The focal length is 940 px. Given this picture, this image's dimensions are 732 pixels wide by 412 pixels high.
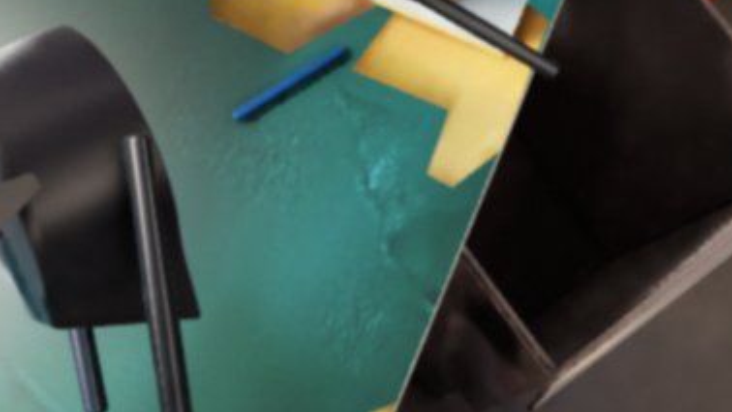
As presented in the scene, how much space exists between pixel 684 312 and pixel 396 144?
0.94 metres

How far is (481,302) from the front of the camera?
2.886 feet

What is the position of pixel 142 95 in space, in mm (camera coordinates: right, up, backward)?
(-172, 85, -716)

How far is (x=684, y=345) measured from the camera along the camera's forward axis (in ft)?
4.88

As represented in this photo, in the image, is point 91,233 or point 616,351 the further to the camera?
point 616,351

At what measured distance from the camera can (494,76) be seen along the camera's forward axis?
753mm

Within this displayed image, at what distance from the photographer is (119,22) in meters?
0.73

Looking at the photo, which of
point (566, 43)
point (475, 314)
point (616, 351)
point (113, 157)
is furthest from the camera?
point (616, 351)

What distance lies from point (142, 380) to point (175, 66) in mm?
240

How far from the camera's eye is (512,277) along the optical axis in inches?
57.96

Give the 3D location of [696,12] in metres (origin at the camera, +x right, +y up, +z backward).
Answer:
(0.343, 0.201, -0.975)

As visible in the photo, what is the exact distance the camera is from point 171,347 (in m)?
0.37

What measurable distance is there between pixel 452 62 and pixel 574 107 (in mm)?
603

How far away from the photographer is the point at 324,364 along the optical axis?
684mm

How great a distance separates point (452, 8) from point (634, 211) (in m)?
0.73

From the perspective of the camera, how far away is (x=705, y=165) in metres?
1.12

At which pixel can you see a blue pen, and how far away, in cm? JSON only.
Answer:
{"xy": [258, 101], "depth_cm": 71.6}
